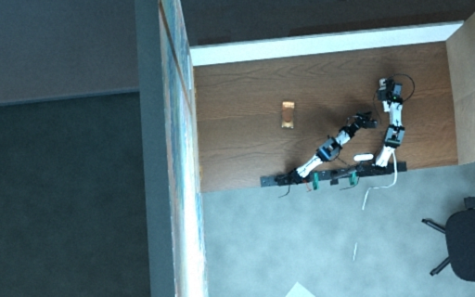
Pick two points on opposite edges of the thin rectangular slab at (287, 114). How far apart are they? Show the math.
True size: about 16.2 cm
Edges: (287, 126), (288, 101)
Size in the image = sqrt((288 - 287)^2 + (126 - 101)^2) = 25 px
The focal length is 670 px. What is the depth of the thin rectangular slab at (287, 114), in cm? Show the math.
Distance = focal length * true size / size in the image = 670 * 16.2 / 25 = 434.2 cm
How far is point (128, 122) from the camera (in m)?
4.891
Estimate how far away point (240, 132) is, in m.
4.135
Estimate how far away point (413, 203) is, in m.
4.873
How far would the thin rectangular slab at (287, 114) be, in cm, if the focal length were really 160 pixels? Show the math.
Distance = focal length * true size / size in the image = 160 * 16.2 / 25 = 103.7 cm
